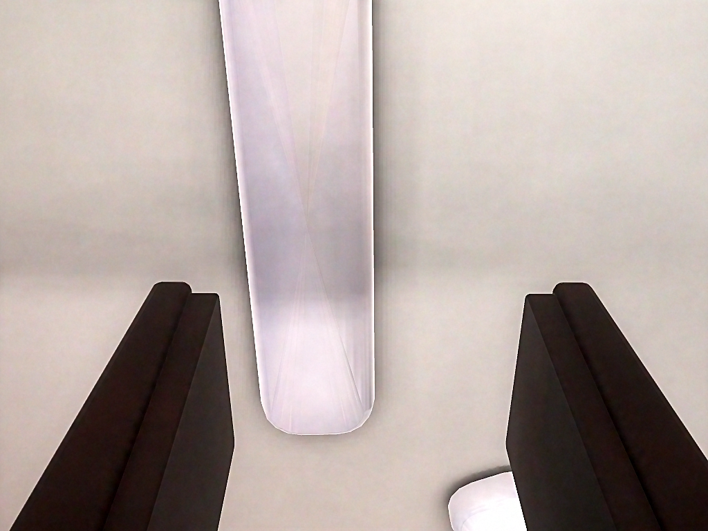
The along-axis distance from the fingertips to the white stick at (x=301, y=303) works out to 32 mm.
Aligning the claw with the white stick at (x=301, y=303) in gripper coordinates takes 10 mm to the left and 11 mm down.
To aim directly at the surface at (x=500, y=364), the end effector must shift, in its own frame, down.
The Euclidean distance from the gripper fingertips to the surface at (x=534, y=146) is 50 mm.
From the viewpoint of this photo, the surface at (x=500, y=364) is 135 mm away.
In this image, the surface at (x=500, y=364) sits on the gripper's right.
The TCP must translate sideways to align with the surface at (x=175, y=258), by 32 mm to the left.
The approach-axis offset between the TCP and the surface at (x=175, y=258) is 40 mm.
